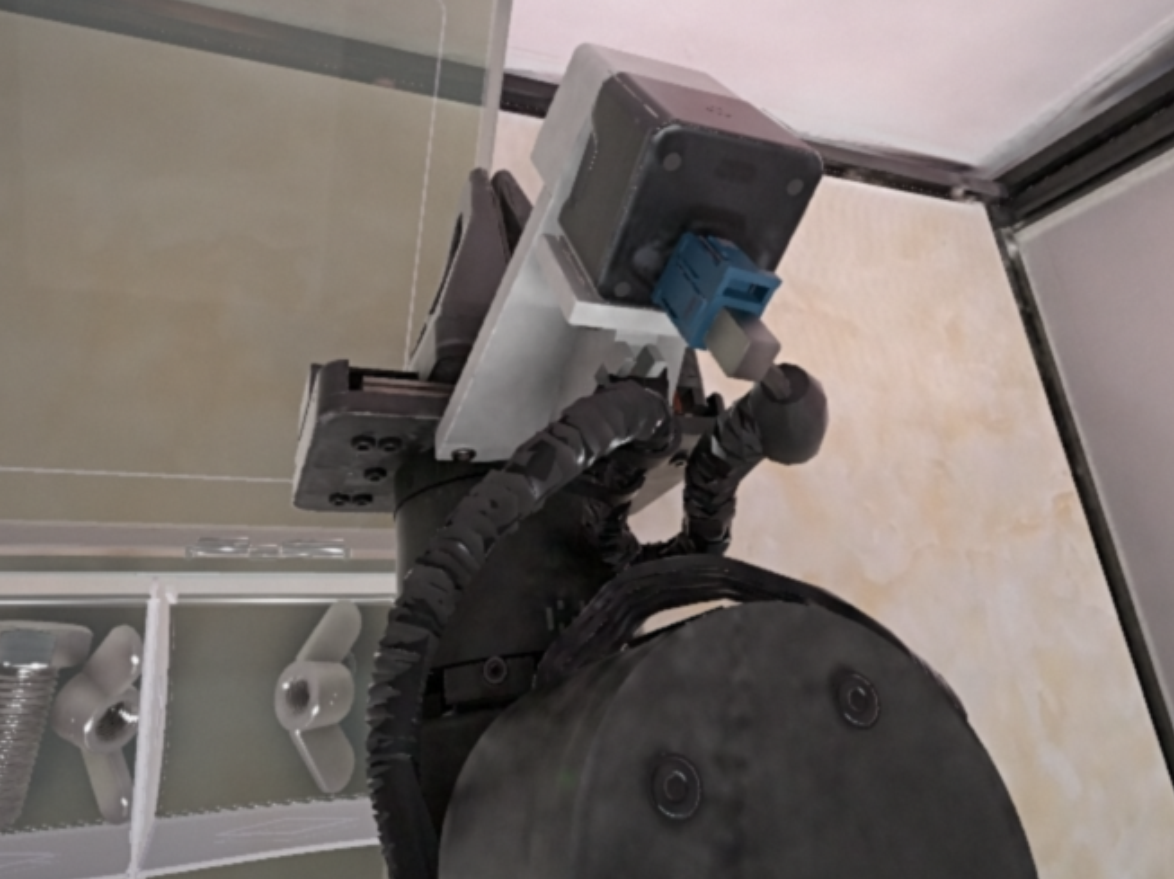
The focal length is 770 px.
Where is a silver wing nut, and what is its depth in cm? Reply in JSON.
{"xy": [297, 694], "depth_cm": 23.8}
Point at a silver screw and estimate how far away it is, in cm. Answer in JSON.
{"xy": [4, 748], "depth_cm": 20.3}
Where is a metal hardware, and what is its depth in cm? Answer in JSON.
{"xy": [94, 700], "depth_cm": 20.8}
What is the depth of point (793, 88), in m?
0.47
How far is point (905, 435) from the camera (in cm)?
38.3
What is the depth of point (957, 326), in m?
0.43
